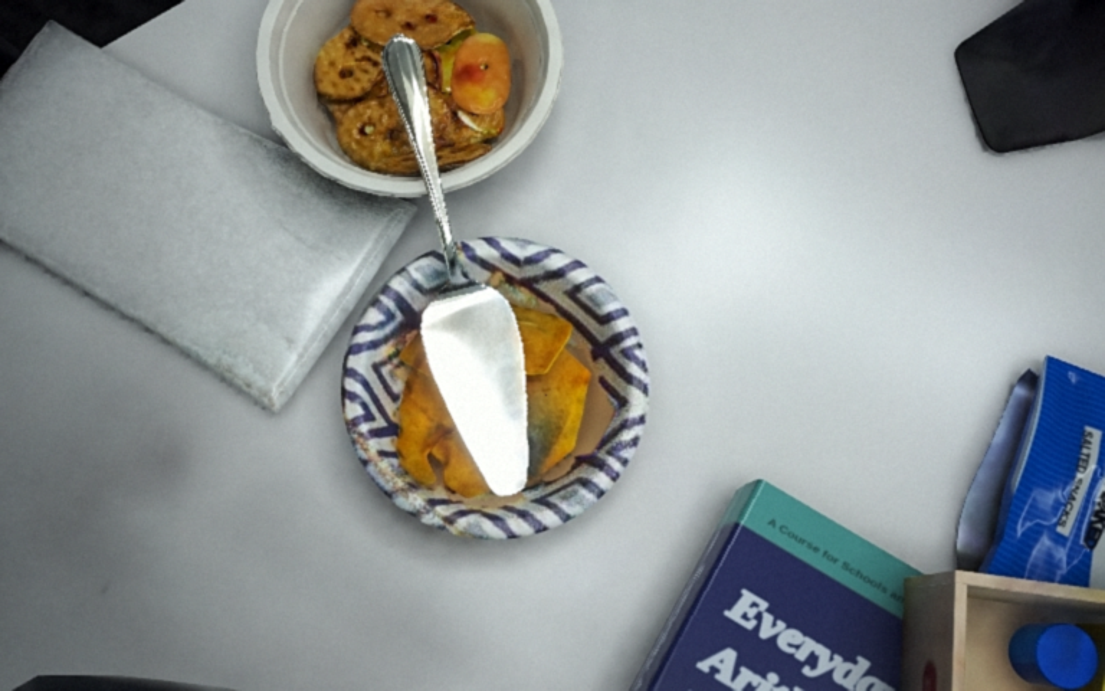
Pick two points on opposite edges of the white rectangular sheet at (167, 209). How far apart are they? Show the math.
Physical size ~ 11.6 cm
Opposite edges: (107, 304), (225, 119)
Size in pixels = sqrt((225 - 107)**2 + (304 - 119)**2) = 219 px
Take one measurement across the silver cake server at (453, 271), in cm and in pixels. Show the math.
Physical size ~ 22.9 cm
Opposite edges: (394, 34), (510, 495)
Size in pixels = sqrt((510 - 394)**2 + (495 - 34)**2) = 475 px
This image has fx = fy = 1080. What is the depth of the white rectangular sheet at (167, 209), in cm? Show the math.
Distance from the camera = focal length * physical size / size in pixels = 1080 * 11.6 / 219 = 57.2 cm
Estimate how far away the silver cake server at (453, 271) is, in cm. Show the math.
Distance from the camera = focal length * physical size / size in pixels = 1080 * 22.9 / 475 = 52.1 cm
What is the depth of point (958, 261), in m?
0.590
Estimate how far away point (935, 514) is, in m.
0.556
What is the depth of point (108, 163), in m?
0.570
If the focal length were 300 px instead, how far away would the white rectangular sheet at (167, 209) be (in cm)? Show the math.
Distance from the camera = focal length * physical size / size in pixels = 300 * 11.6 / 219 = 15.9 cm
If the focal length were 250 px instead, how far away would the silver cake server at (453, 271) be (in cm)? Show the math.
Distance from the camera = focal length * physical size / size in pixels = 250 * 22.9 / 475 = 12.1 cm
